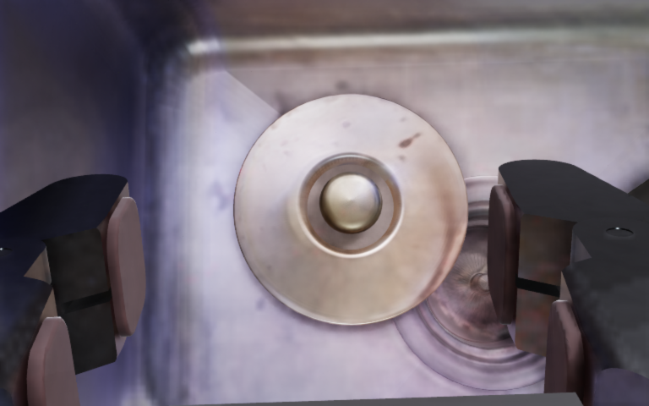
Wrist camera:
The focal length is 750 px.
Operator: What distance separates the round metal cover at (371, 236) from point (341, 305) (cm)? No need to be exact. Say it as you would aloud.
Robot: Four centimetres
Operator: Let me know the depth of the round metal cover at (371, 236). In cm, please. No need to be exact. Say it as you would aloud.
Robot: Forty centimetres
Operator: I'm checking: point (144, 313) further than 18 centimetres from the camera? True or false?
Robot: True
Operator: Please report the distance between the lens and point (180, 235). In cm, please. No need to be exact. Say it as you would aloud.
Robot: Forty centimetres
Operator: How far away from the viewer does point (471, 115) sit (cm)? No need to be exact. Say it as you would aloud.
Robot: Forty-one centimetres
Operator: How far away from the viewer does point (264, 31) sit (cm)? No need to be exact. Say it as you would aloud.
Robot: Forty-one centimetres
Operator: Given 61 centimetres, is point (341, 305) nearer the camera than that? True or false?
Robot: True
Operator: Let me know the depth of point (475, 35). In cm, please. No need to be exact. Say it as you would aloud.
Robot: Forty-one centimetres
